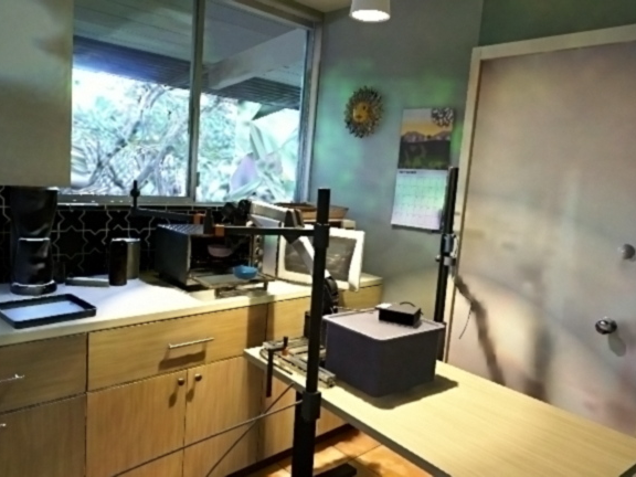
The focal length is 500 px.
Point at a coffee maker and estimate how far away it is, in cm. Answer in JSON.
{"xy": [25, 232], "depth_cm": 190.9}
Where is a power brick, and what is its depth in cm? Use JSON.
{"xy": [405, 314], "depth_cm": 171.6}
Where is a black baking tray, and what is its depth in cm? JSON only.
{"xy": [75, 306], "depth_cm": 183.3}
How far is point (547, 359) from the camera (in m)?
2.146
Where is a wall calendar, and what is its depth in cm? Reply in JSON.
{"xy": [425, 146], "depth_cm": 253.5}
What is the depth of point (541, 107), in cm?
212.8
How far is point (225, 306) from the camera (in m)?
2.061
